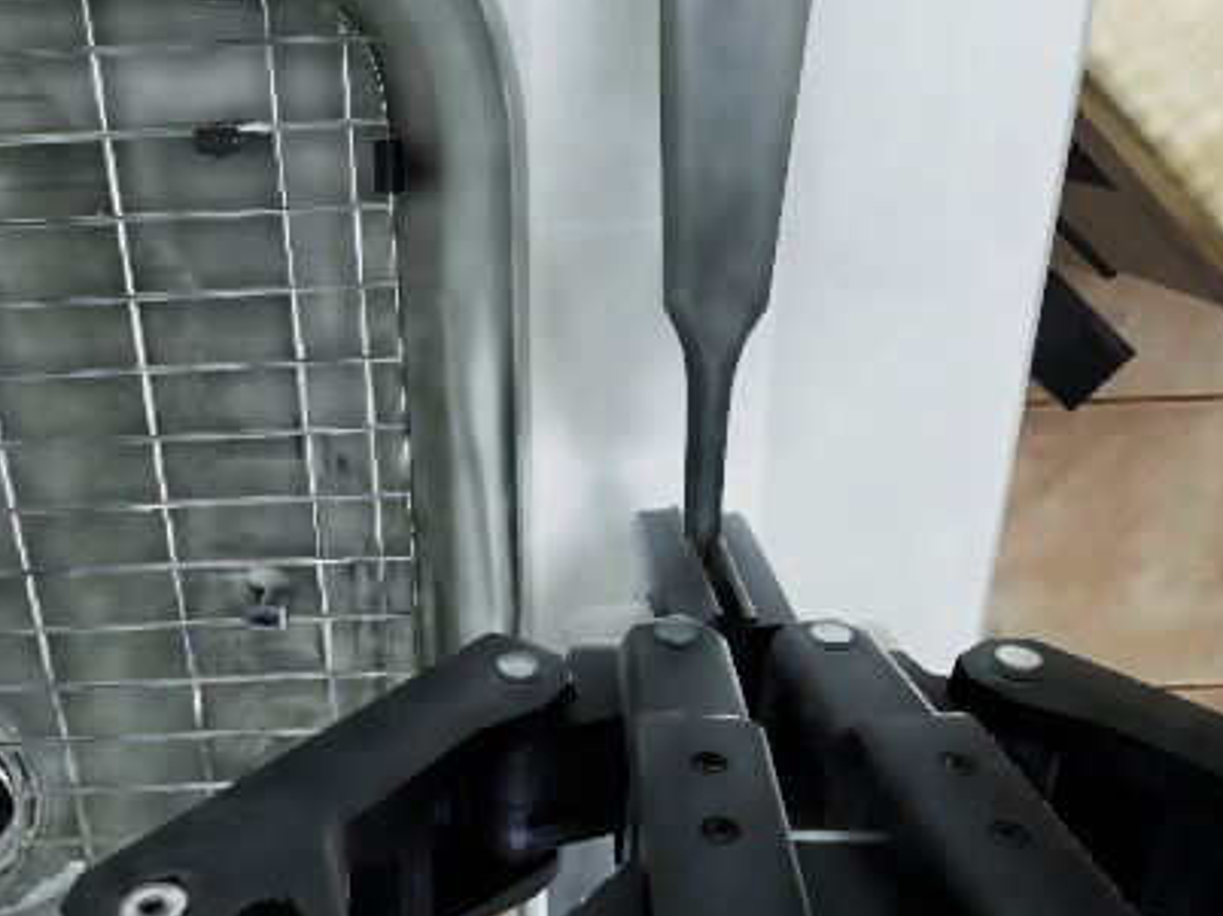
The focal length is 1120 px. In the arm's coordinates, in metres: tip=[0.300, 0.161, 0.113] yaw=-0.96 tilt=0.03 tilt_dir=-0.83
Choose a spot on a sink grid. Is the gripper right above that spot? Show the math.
Sink grid: pixel (229, 141)
Going straight down, the gripper lands at: (642, 480)
Offset right in the picture ~ -0.109 m
Offset up in the picture ~ 0.043 m
Picture right, in the arm's axes = (cos(yaw), sin(yaw)) = (cos(-0.96), sin(-0.96)) = (0.574, -0.819)
Picture up, in the arm's axes = (-sin(yaw), cos(yaw)) = (0.819, 0.574)
Move = offset right * picture right + offset up * picture up = -0.109 * (0.574, -0.819) + 0.043 * (0.819, 0.574) = (-0.027, 0.114) m
Target = tip + move = (0.300, 0.161) + (-0.027, 0.114) = (0.273, 0.275) m
Distance to move = sqrt((-0.027)**2 + 0.114**2) = 0.117 m
Lined up (within 0.02 m)? 0.117 >= 0.02, so no
